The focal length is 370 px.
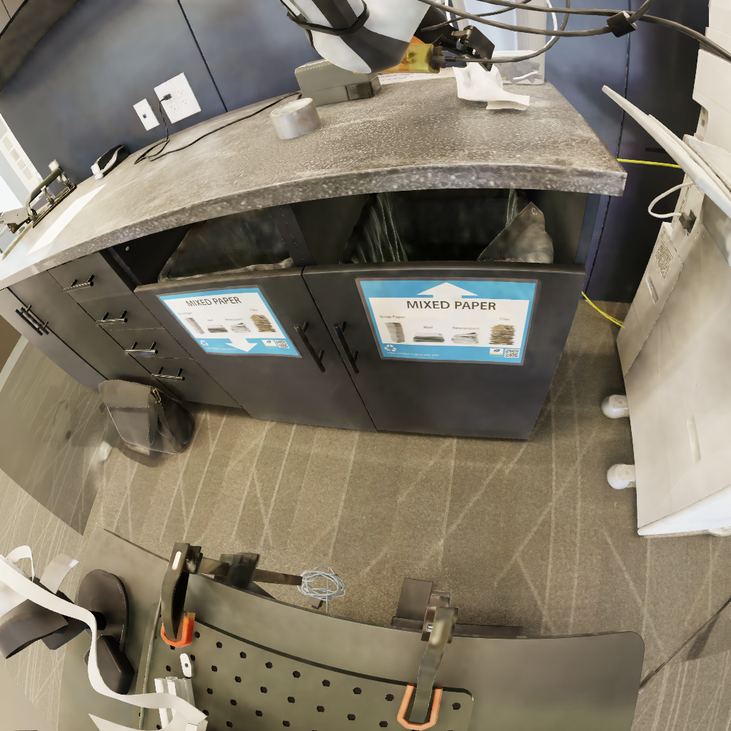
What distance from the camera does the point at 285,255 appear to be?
3.581 ft

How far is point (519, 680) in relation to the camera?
0.625 feet

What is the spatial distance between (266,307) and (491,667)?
2.174 ft

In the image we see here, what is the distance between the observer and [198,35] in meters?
0.66

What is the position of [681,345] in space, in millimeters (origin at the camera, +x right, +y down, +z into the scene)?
(731, -47, 625)

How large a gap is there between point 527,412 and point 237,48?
1.26 m

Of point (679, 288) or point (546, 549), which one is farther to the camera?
point (546, 549)

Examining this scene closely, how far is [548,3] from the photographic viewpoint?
0.40 metres

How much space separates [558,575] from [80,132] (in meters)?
2.22

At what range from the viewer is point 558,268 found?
0.48 meters

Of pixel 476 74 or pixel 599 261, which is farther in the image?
pixel 599 261

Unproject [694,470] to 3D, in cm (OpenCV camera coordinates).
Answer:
(68.5, 21.8, 52.3)

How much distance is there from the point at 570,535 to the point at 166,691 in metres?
0.99

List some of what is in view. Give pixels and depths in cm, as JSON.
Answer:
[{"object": "shoulder bag", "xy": [143, 412], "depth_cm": 118.0}, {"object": "white tissue", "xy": [489, 89], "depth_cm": 45.0}, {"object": "drawer", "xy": [182, 382], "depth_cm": 113.4}, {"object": "cabinet door", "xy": [278, 328], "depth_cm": 74.2}]

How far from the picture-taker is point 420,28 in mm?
320

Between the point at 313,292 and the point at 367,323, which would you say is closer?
the point at 313,292

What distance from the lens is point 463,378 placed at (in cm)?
77.1

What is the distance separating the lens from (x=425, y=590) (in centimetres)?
83.1
